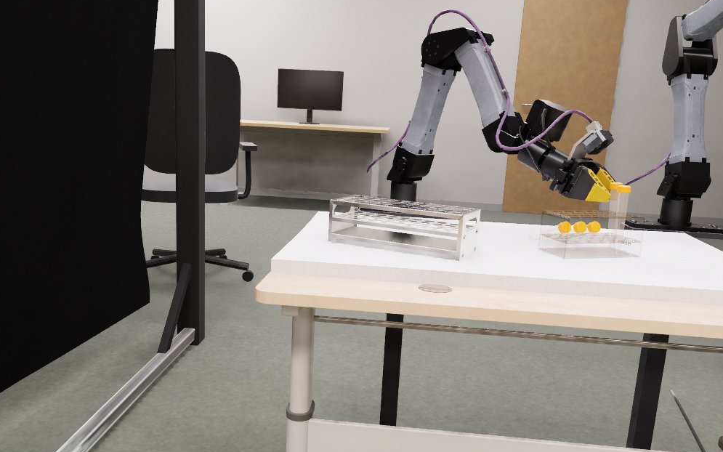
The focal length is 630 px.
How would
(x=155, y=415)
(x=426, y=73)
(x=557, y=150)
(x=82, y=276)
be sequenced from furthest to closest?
(x=82, y=276) > (x=155, y=415) > (x=426, y=73) > (x=557, y=150)

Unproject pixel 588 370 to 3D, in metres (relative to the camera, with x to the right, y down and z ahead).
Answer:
(0.839, 0.536, 2.341)

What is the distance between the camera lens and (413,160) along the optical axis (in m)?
1.449

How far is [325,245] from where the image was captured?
3.589 ft

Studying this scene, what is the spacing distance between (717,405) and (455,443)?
1.519 meters

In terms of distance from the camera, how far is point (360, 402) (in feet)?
6.467

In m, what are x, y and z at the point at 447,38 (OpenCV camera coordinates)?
(0.179, -0.390, 1.340)

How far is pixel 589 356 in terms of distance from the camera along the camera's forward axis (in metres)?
2.487

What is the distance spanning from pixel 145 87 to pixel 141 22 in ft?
0.704

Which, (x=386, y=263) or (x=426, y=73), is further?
(x=426, y=73)

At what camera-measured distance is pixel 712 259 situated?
1.148 metres

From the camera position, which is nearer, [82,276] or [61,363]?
[82,276]

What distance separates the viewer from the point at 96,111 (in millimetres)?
1867

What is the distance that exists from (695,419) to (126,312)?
194.3 centimetres

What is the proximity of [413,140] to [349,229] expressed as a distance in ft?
1.238

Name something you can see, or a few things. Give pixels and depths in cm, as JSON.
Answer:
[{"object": "clear plastic tube rack", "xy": [549, 244], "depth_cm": 111.3}, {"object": "metal tube rack", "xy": [341, 224], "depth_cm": 116.3}]

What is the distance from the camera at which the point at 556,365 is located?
2.378 meters

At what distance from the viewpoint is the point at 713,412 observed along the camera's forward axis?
6.765ft
